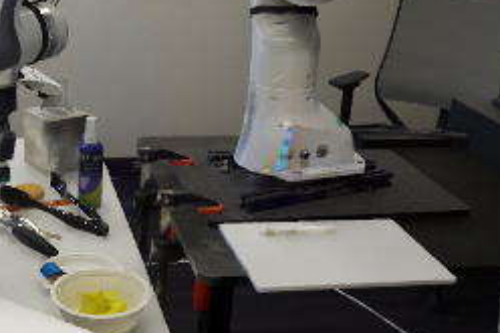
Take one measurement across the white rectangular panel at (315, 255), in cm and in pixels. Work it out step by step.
Physical span ≈ 29.5 cm
Opposite edges: (236, 258), (429, 252)
Apparent span = √((429 − 236)² + (258 − 252)²) = 193 px
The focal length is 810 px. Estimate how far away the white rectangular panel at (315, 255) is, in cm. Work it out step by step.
Distance from the camera = focal length × physical span ÷ apparent span = 810 × 29.5 ÷ 193 = 123.8 cm
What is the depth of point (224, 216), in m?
1.282
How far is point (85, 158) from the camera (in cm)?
162.8
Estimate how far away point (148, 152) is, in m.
1.463
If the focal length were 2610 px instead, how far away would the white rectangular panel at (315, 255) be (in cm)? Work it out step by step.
Distance from the camera = focal length × physical span ÷ apparent span = 2610 × 29.5 ÷ 193 = 398.9 cm
